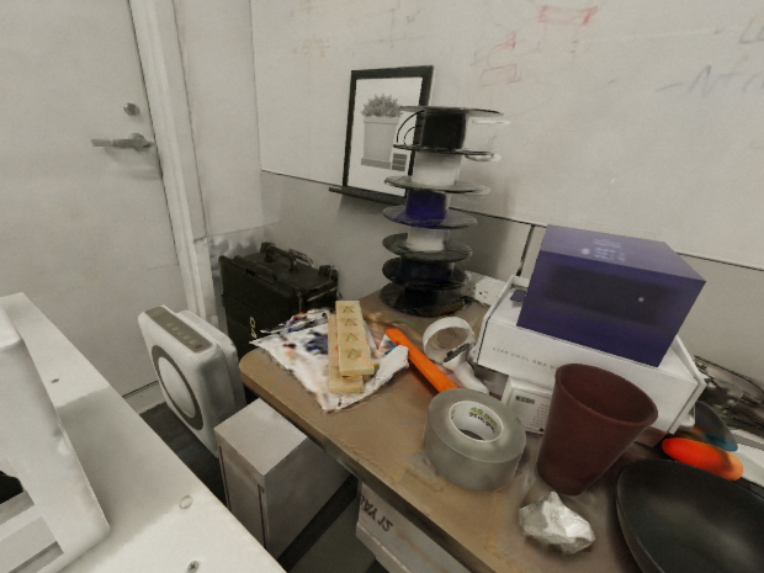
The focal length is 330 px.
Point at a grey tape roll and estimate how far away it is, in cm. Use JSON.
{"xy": [508, 442], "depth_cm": 38.1}
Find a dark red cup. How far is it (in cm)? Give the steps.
Pixel: (567, 457)
Edges: (536, 464), (623, 378)
Apparent size = √((623 − 536)² + (464 − 378)²) = 122 px
Actual size ≈ 14.2 cm
Distance = focal length × actual size / apparent size = 330 × 14.2 / 122 = 38.4 cm
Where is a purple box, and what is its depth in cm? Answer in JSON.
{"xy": [631, 301], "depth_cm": 36.0}
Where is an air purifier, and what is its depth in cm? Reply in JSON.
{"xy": [175, 350], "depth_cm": 101.2}
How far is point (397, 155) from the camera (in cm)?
93.5
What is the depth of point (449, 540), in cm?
33.7
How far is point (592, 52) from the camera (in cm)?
63.1
